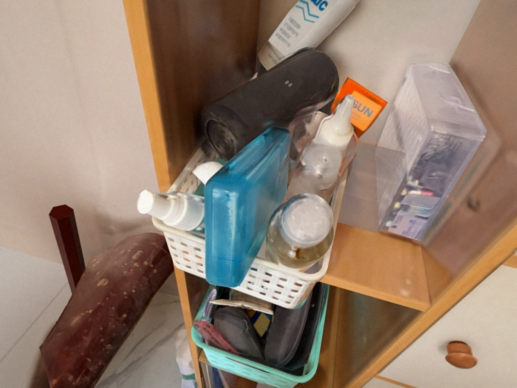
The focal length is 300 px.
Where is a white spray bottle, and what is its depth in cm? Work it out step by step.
Pixel: (177, 206)
Edges: (169, 225), (176, 191)
Apparent size = √((176 - 169)² + (225 - 191)²) = 35 px
Real size ≈ 2.4 cm
Depth = focal length · real size / apparent size = 300 · 2.4 / 35 = 20.6 cm
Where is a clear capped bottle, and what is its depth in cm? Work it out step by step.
Pixel: (326, 153)
Edges: (306, 145), (346, 161)
Apparent size = √((346 - 306)² + (161 - 145)²) = 43 px
Real size ≈ 3.1 cm
Depth = focal length · real size / apparent size = 300 · 3.1 / 43 = 21.6 cm
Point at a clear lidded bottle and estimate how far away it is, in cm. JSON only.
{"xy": [305, 218], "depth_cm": 15.2}
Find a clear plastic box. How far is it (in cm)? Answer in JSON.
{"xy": [431, 148], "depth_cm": 25.8}
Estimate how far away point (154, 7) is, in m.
0.172
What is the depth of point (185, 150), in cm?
26.4
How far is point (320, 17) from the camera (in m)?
0.335
